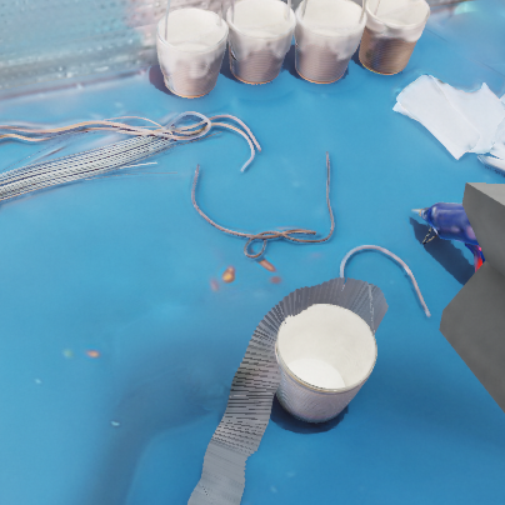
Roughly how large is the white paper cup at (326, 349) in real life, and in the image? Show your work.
True size: about 9.0 cm
Edges: (326, 303), (326, 420)
Size in the image = 420 - 303 = 117 px
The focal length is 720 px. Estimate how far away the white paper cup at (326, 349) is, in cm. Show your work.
Depth = focal length * true size / size in the image = 720 * 9.0 / 117 = 55.4 cm
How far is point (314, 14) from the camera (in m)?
0.800
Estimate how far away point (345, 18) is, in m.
0.796
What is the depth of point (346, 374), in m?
0.574
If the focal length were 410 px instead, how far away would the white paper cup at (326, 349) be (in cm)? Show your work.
Depth = focal length * true size / size in the image = 410 * 9.0 / 117 = 31.5 cm
